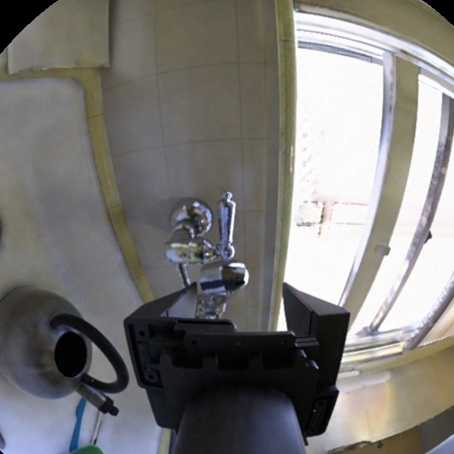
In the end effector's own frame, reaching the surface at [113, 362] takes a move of 0.152 metres left, 0.102 metres down and 0.009 metres forward.
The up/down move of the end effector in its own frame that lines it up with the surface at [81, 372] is 0.159 metres down.
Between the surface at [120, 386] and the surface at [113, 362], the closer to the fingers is the surface at [113, 362].
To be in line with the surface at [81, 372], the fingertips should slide 0.246 metres left.
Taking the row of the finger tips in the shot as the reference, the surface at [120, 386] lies below it.
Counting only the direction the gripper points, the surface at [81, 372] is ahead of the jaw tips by 0.031 metres.
